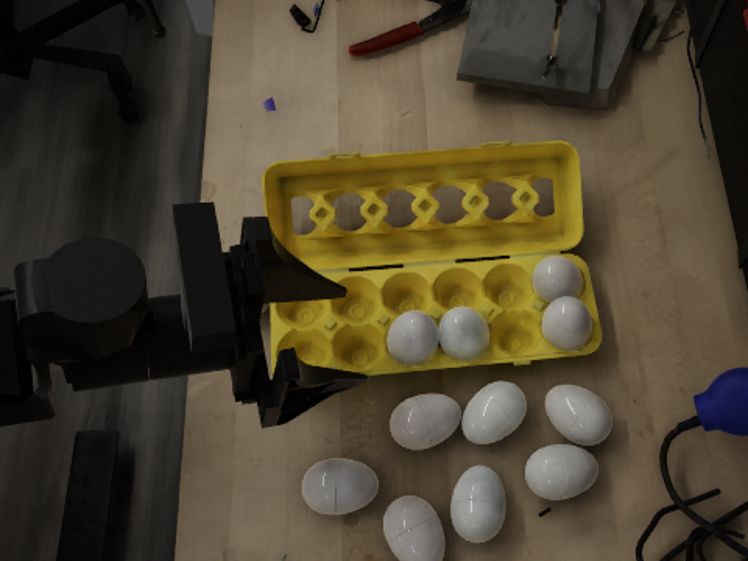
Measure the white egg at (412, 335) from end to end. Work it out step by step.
True size ≈ 5.0 cm
Edges: (412, 310), (412, 366)
Size in pixels = 366 − 310 = 56 px
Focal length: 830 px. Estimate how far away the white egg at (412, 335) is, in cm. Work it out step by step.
Distance = focal length × true size ÷ size in pixels = 830 × 5.0 ÷ 56 = 74.1 cm
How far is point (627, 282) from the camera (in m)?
0.808
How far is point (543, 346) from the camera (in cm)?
73.8
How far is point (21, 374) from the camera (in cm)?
52.1
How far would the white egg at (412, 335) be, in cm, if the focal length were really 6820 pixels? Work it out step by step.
Distance = focal length × true size ÷ size in pixels = 6820 × 5.0 ÷ 56 = 608.9 cm
